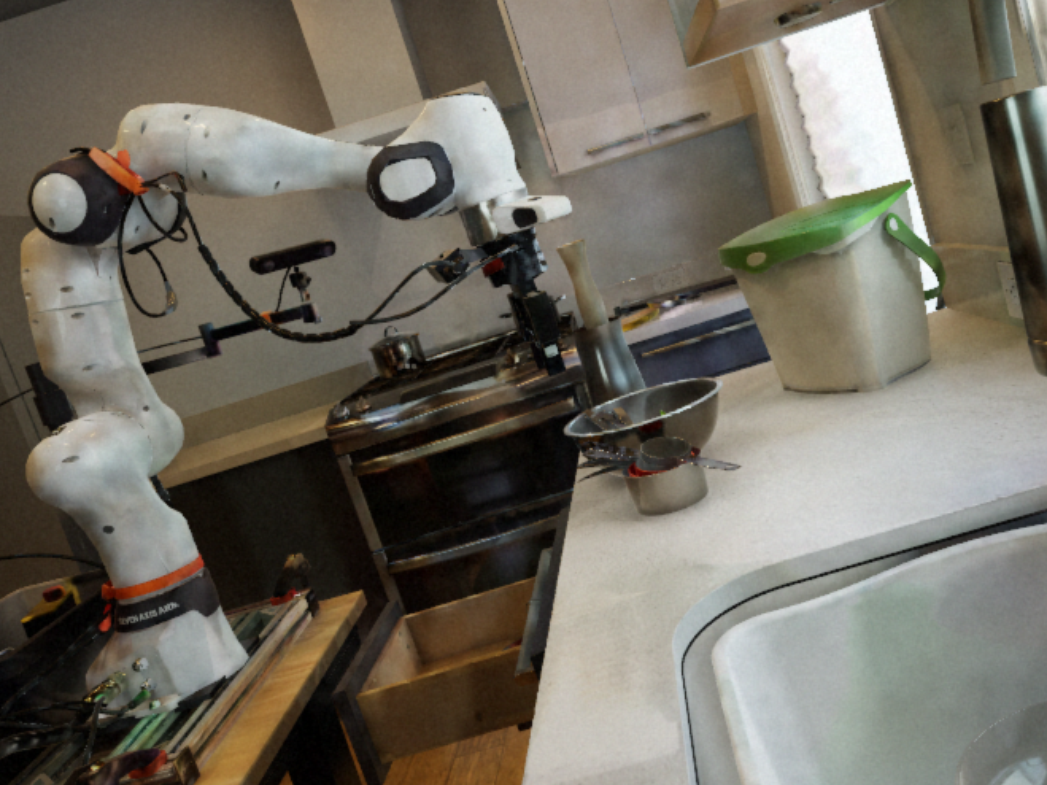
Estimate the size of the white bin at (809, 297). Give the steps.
Physical span ≈ 25.6 cm
Edge pixels: (809, 205), (878, 389)
Span in the image = √((878 − 809)² + (389 − 205)²) = 197 px
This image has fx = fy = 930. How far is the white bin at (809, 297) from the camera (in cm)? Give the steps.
Distance from the camera = focal length × physical span / span in the image = 930 × 25.6 / 197 = 120.9 cm
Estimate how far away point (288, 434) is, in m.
2.753
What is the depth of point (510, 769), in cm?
232.0
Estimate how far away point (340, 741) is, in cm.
132.7
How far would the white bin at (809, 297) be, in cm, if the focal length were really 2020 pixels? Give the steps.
Distance from the camera = focal length × physical span / span in the image = 2020 × 25.6 / 197 = 262.5 cm
